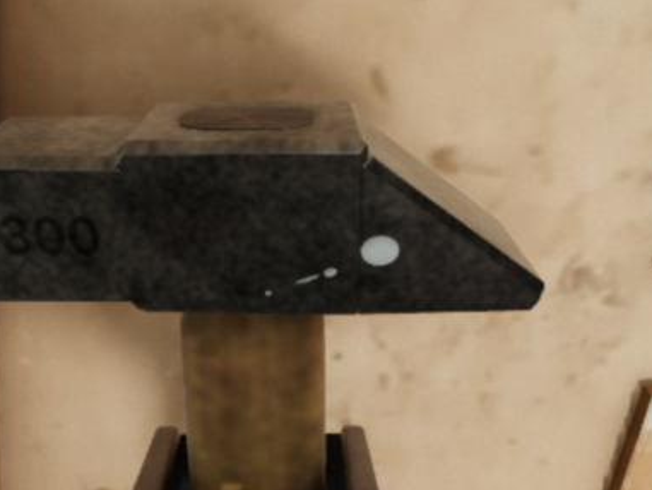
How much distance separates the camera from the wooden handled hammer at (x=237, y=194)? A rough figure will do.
~7 centimetres.
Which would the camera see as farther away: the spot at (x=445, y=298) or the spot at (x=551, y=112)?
The spot at (x=551, y=112).
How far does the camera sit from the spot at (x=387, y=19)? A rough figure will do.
~12 centimetres.
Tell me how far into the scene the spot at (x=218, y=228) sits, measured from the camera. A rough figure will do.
~8 centimetres.
